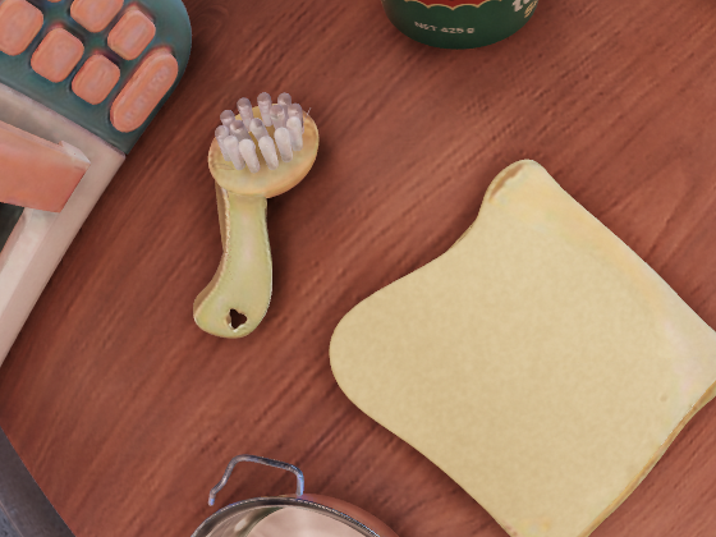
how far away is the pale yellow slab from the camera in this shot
16.7 cm

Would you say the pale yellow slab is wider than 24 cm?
No

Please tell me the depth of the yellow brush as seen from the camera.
15.9 cm

